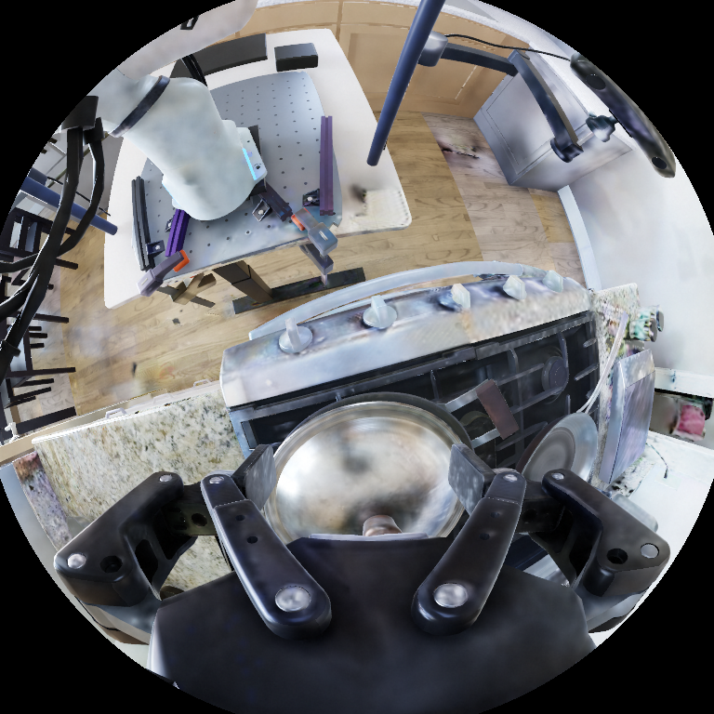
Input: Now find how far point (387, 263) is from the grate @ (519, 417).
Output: Approximately 1.092 m.
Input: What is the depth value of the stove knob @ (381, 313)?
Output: Somewhere near 0.348 m.
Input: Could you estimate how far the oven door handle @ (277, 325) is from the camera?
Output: Its depth is about 0.424 m.
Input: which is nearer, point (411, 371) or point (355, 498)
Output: Point (355, 498) is closest.
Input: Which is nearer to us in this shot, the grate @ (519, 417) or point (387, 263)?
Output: The grate @ (519, 417).
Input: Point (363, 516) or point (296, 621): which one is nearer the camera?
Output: Point (296, 621).
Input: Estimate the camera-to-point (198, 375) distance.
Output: The camera is 1.208 m from point (198, 375).
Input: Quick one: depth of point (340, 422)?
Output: Roughly 0.272 m from the viewpoint.
